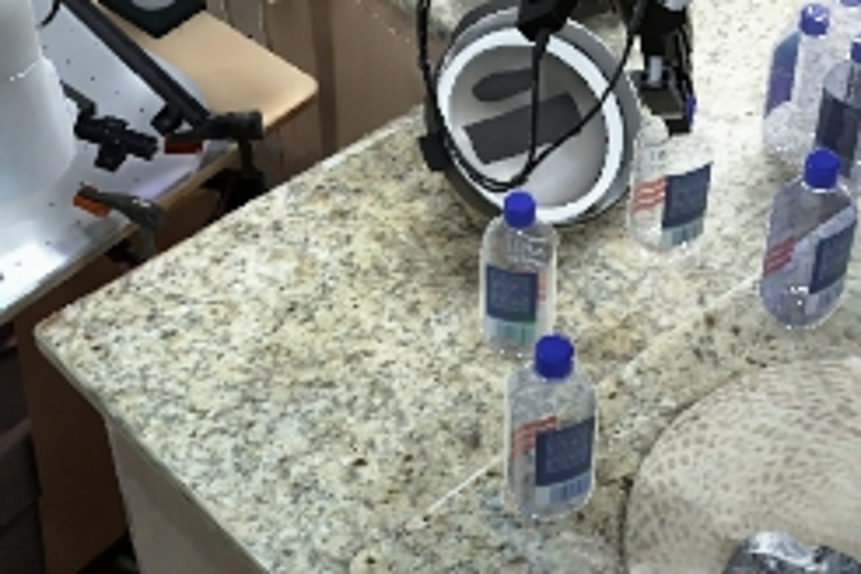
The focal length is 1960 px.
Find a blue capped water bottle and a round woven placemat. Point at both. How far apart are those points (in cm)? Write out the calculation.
Blue capped water bottle: at (789, 278), depth ≈ 166.3 cm
Round woven placemat: at (813, 442), depth ≈ 162.5 cm
Gap in the image plane ≈ 13.7 cm
Depth gap = 166.3 − 162.5 = 3.8 cm
Total distance = √(gap in the image plane² + depth gap²) = √(13.7² + 3.8²) = 14.2 cm
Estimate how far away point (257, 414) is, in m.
1.770
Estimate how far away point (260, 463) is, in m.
1.733
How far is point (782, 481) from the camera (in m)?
1.597
